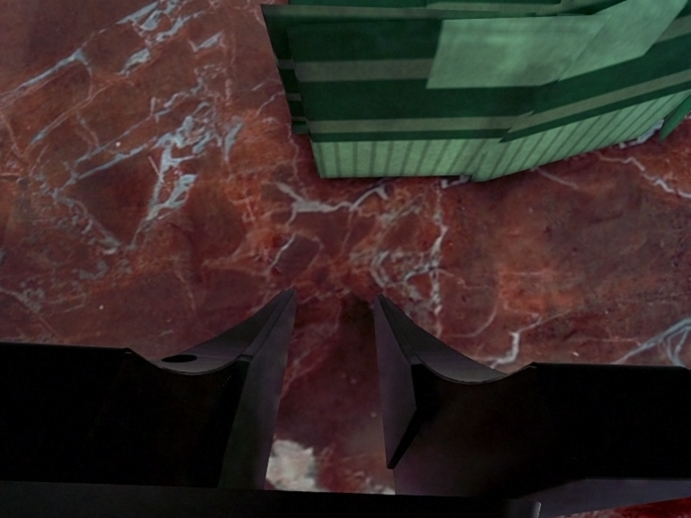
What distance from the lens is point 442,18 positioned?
8.4cm

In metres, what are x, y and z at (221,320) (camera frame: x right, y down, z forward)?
(-0.056, 0.028, 0.159)

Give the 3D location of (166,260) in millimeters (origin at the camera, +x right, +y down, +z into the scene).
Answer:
(-82, 1, 161)

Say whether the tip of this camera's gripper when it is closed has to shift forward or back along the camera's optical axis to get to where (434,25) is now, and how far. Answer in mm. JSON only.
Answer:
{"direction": "back", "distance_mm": 60}

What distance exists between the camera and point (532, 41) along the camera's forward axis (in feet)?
0.29

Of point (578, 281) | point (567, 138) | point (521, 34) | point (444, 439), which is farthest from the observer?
point (578, 281)

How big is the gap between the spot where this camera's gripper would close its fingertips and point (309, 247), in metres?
0.03

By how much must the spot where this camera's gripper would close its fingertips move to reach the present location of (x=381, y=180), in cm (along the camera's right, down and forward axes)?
(2.2, -5.0, 2.2)

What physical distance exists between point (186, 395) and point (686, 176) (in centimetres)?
23.0

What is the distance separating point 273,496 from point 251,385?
0.183ft

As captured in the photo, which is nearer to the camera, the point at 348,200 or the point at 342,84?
the point at 342,84

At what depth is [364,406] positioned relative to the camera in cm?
15.7

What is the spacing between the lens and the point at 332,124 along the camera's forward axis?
0.12m

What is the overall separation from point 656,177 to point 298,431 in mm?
206

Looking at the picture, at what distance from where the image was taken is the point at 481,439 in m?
0.05

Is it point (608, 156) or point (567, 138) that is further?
point (608, 156)

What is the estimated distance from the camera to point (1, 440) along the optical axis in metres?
0.03

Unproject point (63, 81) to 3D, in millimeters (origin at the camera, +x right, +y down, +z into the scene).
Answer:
(-135, -85, 168)

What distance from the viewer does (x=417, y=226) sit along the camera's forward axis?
16.5 cm

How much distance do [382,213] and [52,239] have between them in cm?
15.3

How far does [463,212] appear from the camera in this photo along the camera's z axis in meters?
0.17

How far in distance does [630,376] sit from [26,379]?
0.194 feet

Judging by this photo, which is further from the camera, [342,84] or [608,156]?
[608,156]

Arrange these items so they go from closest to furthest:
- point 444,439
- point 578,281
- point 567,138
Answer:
point 444,439, point 567,138, point 578,281

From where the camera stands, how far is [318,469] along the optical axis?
0.15 metres

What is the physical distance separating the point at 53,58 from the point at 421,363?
21.7 centimetres

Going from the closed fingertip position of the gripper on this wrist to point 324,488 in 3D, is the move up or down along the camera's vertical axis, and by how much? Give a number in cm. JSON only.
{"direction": "down", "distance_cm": 8.8}
